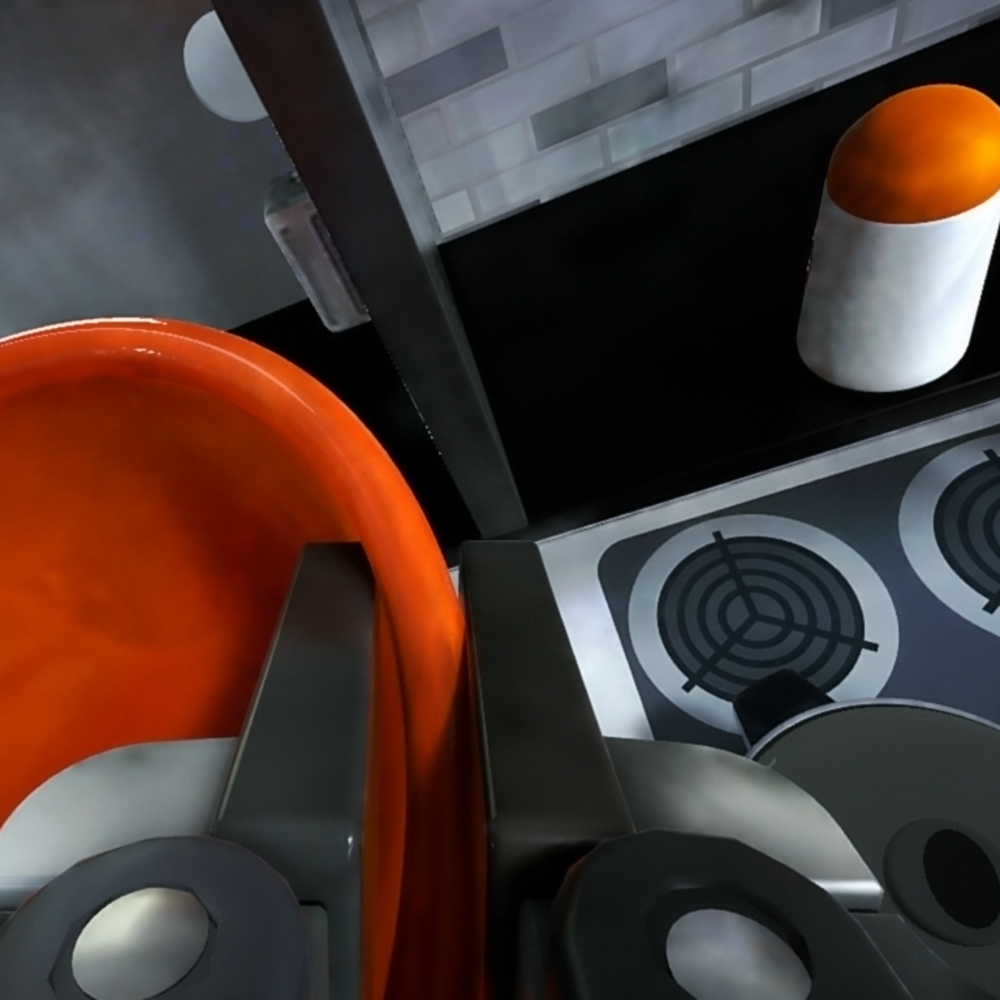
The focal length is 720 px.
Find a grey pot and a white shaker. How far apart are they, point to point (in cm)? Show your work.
Grey pot: pixel (785, 708), depth ≈ 27.2 cm
White shaker: pixel (918, 214), depth ≈ 12.8 cm
Difference in the image plane ≈ 14.0 cm
Depth difference = 27.2 − 12.8 = 14.4 cm
Total distance = √(difference in the image plane² + depth difference²) = √(14.0² + 14.4²) = 20.1 cm
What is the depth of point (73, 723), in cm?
11.4
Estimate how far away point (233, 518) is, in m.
0.100
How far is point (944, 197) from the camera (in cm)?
12.5
